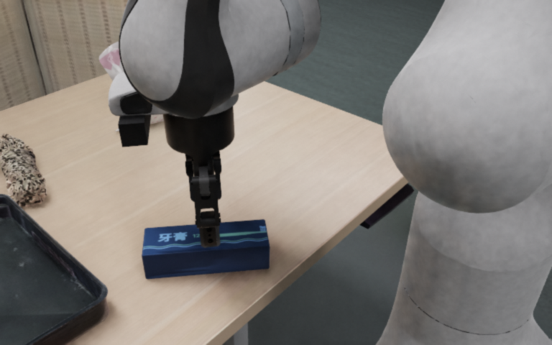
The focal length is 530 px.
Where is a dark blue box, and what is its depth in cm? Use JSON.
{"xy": [185, 254], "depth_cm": 64.2}
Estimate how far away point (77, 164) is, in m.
0.872
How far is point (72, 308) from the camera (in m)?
0.612
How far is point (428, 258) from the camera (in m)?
0.408
